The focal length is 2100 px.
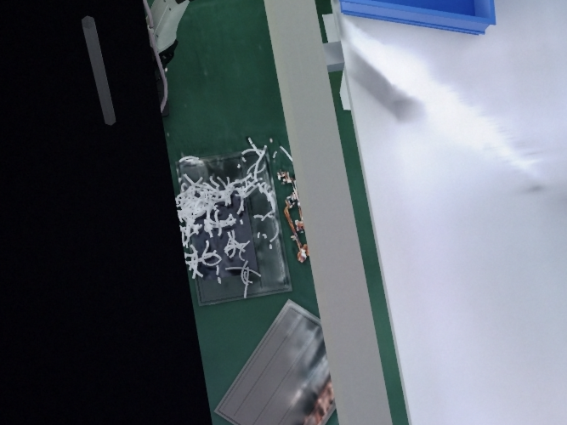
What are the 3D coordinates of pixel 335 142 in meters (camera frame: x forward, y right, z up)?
(3.006, 0.074, 0.100)

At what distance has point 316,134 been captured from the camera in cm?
300.8

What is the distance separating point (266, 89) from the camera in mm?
4125

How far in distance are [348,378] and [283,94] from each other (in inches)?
18.80

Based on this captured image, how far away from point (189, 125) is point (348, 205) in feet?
3.822

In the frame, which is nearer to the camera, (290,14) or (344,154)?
(290,14)

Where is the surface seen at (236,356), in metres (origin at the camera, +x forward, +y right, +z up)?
(4.004, -0.089, -0.275)

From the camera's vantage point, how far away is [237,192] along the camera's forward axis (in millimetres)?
4074

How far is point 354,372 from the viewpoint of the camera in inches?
115.39

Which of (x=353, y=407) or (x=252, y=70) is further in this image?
(x=252, y=70)

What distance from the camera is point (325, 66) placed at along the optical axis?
9.945ft

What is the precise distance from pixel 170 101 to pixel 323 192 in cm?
117.6

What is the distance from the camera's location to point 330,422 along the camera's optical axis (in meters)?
3.979

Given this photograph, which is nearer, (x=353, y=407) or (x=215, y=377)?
(x=353, y=407)

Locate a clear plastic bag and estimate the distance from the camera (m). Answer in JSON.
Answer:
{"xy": [276, 280], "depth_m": 4.038}

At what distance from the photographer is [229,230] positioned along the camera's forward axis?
13.310 ft

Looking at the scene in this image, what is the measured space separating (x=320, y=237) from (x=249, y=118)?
116.4 centimetres

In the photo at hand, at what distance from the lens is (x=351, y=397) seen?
292.3 centimetres
